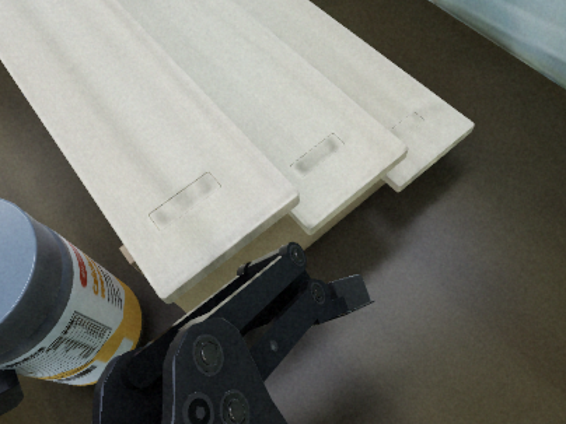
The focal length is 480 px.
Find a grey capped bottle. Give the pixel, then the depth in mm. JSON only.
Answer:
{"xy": [73, 325], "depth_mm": 181}

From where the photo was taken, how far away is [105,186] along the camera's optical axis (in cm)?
16.0

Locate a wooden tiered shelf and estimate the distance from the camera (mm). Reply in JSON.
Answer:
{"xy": [154, 118], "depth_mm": 170}

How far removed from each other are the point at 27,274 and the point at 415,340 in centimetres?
18.3

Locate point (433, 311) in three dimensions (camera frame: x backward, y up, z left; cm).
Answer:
(-25.7, -5.0, -7.6)

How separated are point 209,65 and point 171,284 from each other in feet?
0.405

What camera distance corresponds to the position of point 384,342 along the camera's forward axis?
253 millimetres

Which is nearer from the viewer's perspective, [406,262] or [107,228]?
[406,262]

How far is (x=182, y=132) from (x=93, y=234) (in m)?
0.150

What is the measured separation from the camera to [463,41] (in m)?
0.324

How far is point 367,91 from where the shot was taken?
0.855 feet

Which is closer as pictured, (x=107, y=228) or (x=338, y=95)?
(x=338, y=95)

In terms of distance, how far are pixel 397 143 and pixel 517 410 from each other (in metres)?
0.138

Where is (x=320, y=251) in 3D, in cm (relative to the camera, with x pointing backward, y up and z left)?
(-27.4, -2.1, -2.0)

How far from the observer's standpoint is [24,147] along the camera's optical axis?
1.039 feet

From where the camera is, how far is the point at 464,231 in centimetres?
27.2

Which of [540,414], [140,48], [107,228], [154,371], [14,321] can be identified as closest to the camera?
[154,371]

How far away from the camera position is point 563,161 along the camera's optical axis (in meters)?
0.284

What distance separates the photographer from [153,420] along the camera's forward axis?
96 mm
